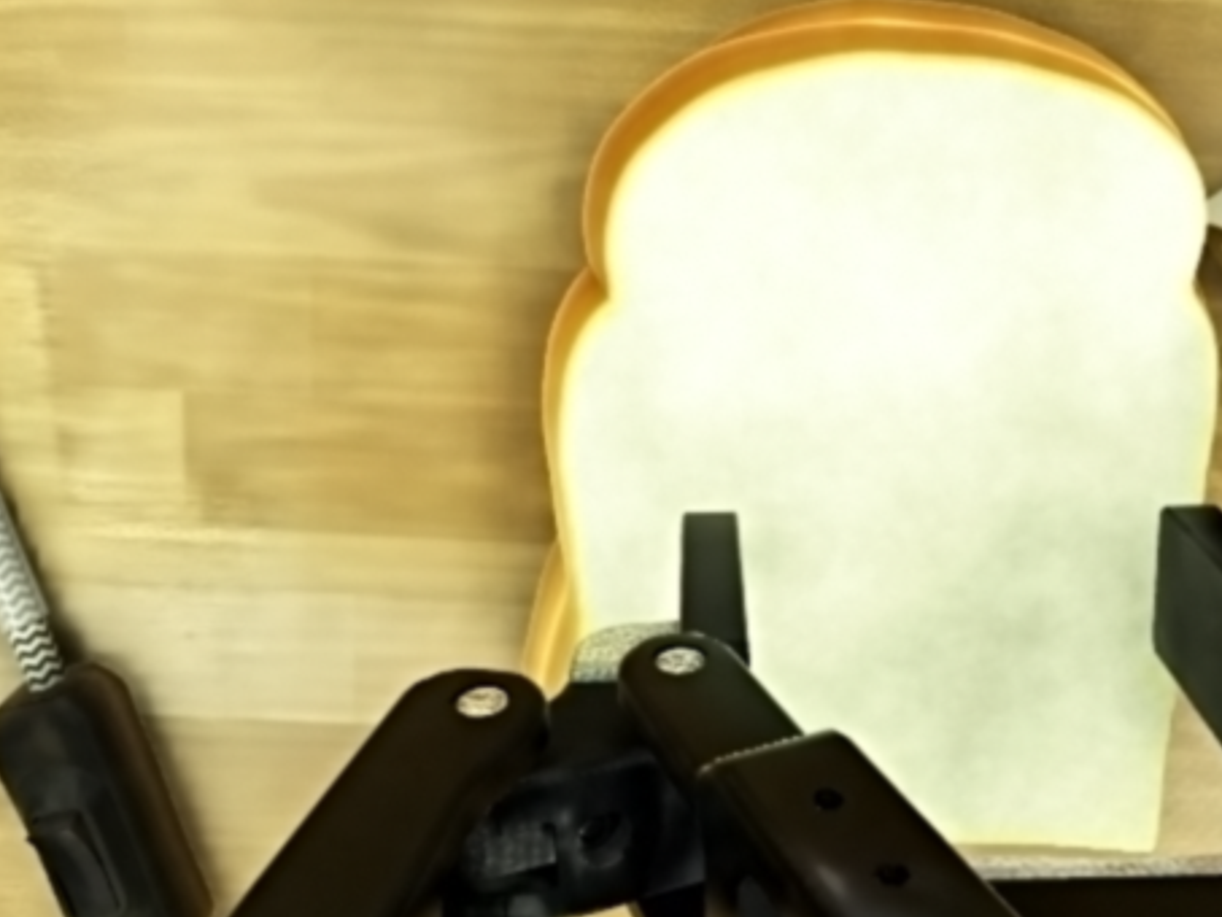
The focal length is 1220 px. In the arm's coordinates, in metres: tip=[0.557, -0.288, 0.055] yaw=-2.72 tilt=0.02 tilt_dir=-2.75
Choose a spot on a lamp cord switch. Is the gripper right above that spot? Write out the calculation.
Lamp cord switch: at (74, 740)
Spot straight below the gripper: (912, 500)
Offset right in the picture ≈ -0.148 m
Offset up in the picture ≈ -0.053 m
Picture right, in the arm's axes = (cos(yaw), sin(yaw)) = (cos(-2.72), sin(-2.72)) = (-0.912, -0.409)
Picture up, in the arm's axes = (-sin(yaw), cos(yaw)) = (0.409, -0.912)
Move = offset right · picture right + offset up · picture up = -0.148 · (-0.912, -0.409) + (-0.053) · (0.409, -0.912) = (0.113, 0.109) m
New position = tip + move = (0.557, -0.288) + (0.113, 0.109) = (0.670, -0.179) m
Length of the move = √(0.113² + 0.109²) = 0.157 m
Lined up (within 0.02 m)? 0.157 ≥ 0.02, so no
